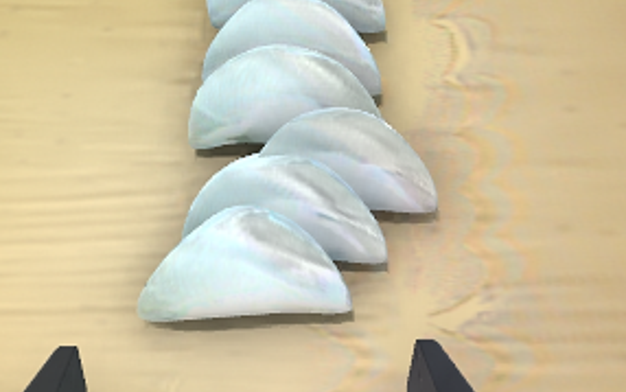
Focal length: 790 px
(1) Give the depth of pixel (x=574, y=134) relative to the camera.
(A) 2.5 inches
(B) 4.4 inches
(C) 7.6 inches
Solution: C
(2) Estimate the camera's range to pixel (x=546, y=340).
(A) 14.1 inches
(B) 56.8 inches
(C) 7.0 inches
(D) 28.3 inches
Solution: C
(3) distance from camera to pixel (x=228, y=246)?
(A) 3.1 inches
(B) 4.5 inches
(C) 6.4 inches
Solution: C
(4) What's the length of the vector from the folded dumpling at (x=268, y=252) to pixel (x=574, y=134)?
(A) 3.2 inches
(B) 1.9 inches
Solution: A
